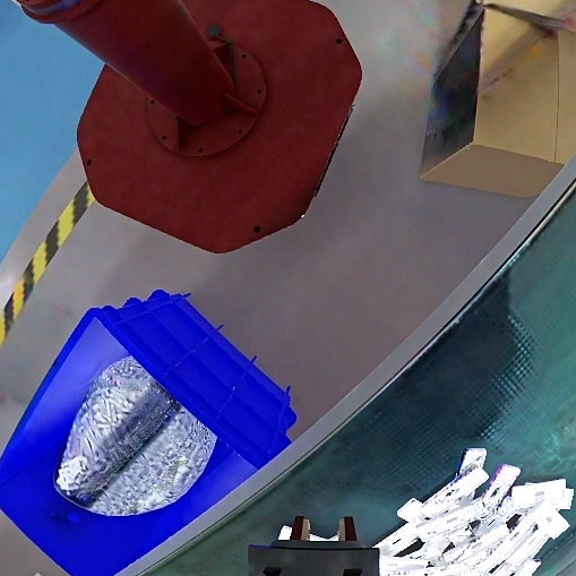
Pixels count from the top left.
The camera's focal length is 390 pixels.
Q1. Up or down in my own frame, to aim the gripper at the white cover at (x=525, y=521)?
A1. down

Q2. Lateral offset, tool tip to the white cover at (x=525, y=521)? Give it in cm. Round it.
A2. 11 centimeters right

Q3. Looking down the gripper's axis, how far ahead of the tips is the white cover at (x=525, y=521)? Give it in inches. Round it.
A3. 1 inch

